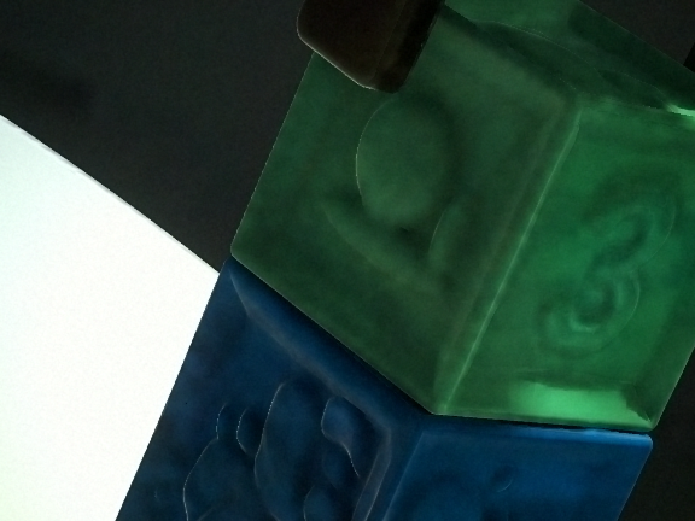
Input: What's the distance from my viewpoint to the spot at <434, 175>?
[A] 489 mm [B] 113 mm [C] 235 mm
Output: [A] 489 mm
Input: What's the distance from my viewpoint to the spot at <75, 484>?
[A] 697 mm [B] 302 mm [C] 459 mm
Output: [A] 697 mm
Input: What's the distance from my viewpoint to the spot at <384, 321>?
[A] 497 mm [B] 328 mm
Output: [A] 497 mm
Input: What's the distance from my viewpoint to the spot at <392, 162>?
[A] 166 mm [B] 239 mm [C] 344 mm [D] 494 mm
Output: [D] 494 mm
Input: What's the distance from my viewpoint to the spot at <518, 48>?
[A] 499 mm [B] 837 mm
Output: [A] 499 mm
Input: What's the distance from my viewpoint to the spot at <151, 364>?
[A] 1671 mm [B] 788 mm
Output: [B] 788 mm
